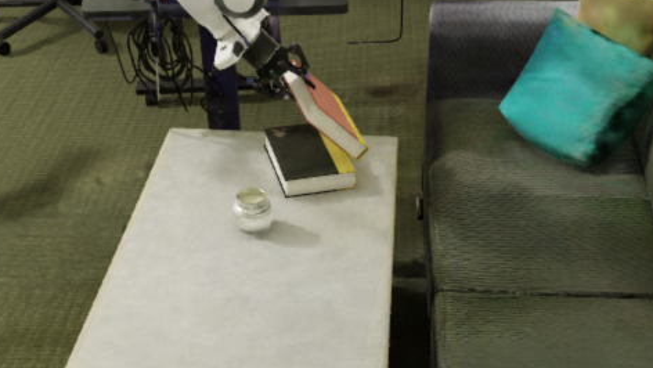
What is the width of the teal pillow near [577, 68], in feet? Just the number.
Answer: 1.0
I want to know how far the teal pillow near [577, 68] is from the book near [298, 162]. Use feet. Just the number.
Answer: 2.3
